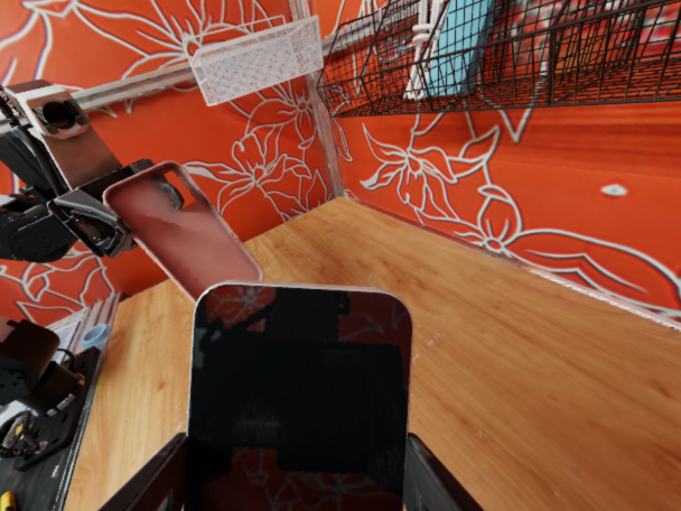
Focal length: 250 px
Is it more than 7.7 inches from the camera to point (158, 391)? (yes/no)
Yes.
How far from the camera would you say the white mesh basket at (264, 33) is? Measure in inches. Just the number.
17.8
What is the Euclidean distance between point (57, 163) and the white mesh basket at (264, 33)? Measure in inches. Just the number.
17.5
